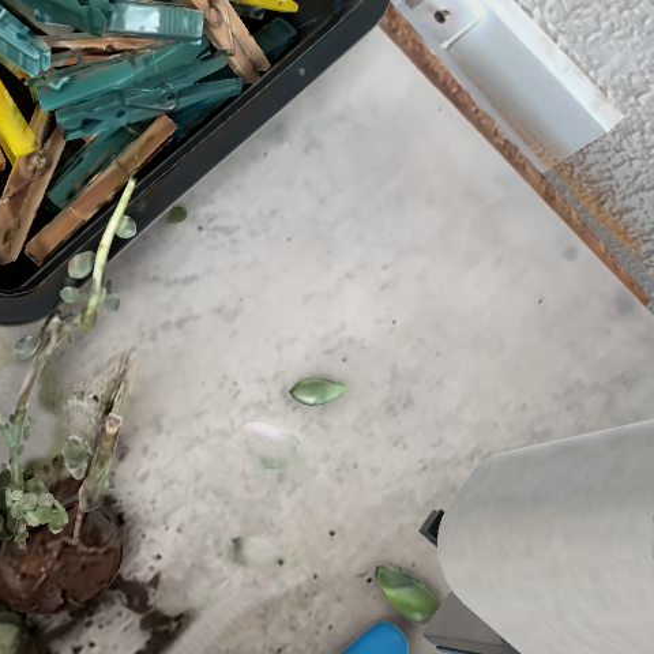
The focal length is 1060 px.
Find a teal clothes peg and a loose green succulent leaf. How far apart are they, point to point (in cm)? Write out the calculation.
Teal clothes peg: pixel (116, 105), depth ~ 43.4 cm
Loose green succulent leaf: pixel (316, 387), depth ~ 45.9 cm
Offset across the image ~ 14.5 cm
Depth offset = 45.9 - 43.4 = 2.5 cm
Total distance = sqrt(offset across the image**2 + depth offset**2) = sqrt(14.5**2 + 2.5**2) = 14.7 cm
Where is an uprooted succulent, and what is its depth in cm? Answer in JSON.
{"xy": [82, 560], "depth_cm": 40.3}
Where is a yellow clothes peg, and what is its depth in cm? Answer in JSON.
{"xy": [14, 142], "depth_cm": 42.4}
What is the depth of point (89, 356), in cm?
44.4
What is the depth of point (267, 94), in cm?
41.8
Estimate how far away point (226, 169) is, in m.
0.47
